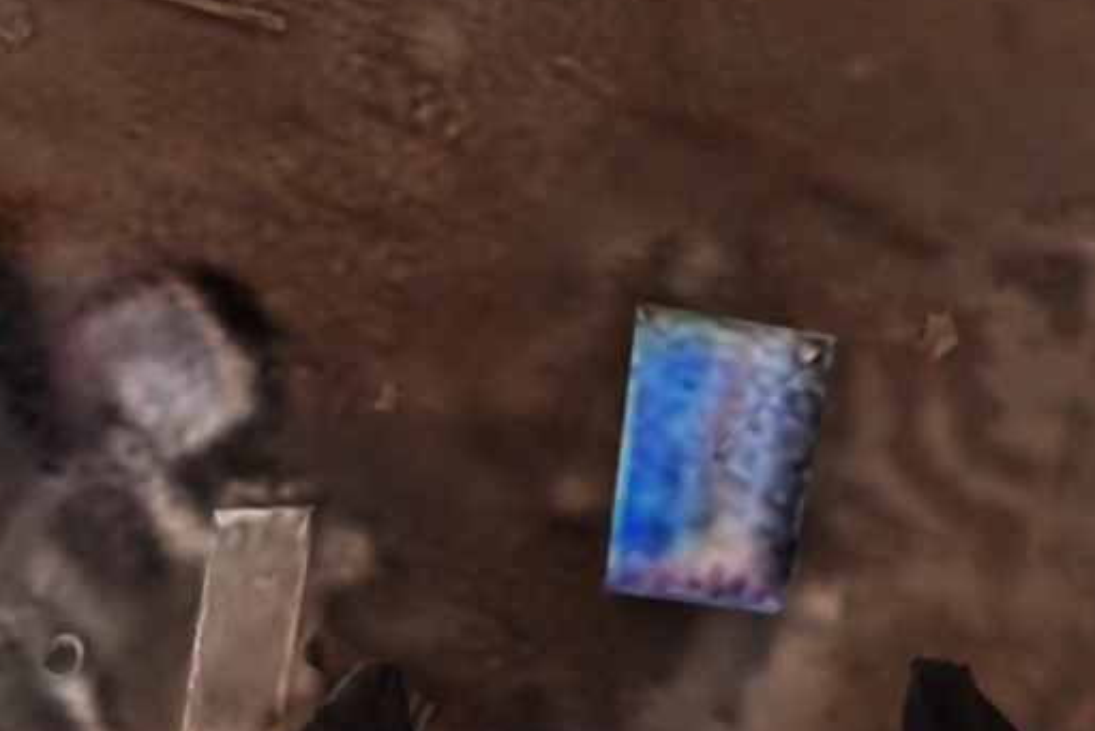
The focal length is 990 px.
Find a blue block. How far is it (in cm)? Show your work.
Position in the image: (699, 376)
Edge pixels: (689, 601), (736, 319)
Span in pixels = √((736 - 689)² + (601 - 319)²) = 286 px
True span ≈ 3.7 cm
Distance from the camera = focal length × true span / span in pixels = 990 × 3.7 / 286 = 12.8 cm
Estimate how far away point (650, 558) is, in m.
0.12
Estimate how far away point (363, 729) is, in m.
0.09
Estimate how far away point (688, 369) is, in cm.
12.8
